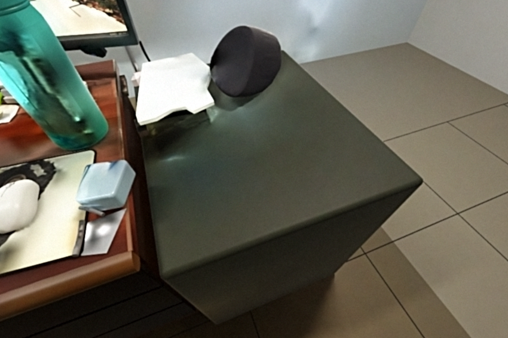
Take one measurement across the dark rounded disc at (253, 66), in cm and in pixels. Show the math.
Physical span ≈ 19.7 cm
Endpoints: (217, 45), (274, 78)
Span in the image = √((274 − 217)² + (78 − 45)²) = 66 px
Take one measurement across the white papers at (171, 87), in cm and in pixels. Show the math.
Physical span ≈ 19.7 cm
Endpoints: (138, 94), (210, 79)
Span in the image = √((210 − 138)² + (94 − 79)²) = 74 px
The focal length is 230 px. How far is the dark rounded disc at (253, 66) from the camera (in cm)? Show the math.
Depth = focal length × physical span ÷ span in the image = 230 × 19.7 ÷ 66 = 68.7 cm
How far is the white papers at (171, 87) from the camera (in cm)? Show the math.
Depth = focal length × physical span ÷ span in the image = 230 × 19.7 ÷ 74 = 61.2 cm
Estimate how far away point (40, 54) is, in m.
0.357
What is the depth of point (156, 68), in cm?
68.3
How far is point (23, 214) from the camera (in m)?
0.366
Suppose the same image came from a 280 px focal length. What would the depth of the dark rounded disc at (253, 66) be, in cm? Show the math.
Depth = focal length × physical span ÷ span in the image = 280 × 19.7 ÷ 66 = 83.6 cm
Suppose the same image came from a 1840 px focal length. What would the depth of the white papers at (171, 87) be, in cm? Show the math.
Depth = focal length × physical span ÷ span in the image = 1840 × 19.7 ÷ 74 = 489.8 cm
